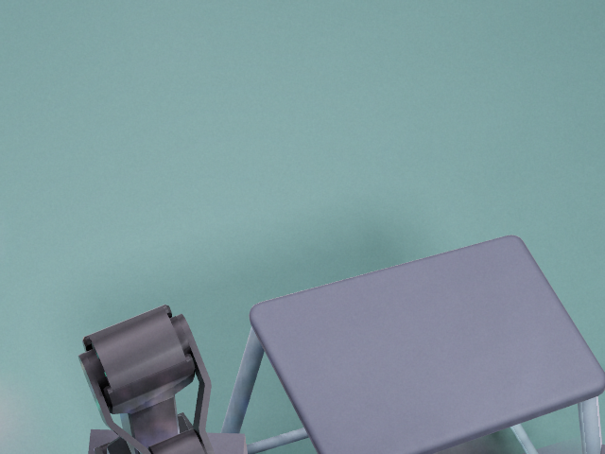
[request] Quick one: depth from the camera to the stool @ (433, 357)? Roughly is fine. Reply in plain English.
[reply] The stool @ (433, 357) sits about 2.3 meters away.
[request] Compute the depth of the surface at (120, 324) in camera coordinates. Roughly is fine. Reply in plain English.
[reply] Somewhere near 1.8 meters.
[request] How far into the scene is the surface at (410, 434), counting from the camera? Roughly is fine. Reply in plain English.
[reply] 2.3 meters.
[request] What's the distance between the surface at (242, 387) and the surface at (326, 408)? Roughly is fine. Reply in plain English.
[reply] About 0.2 meters.
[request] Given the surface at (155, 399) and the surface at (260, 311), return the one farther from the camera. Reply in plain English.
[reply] It's the surface at (260, 311).
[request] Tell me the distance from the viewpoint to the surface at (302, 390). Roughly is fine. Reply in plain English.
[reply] The camera is 2.3 meters from the surface at (302, 390).
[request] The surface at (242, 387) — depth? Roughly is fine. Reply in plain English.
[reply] It's 2.5 meters away.
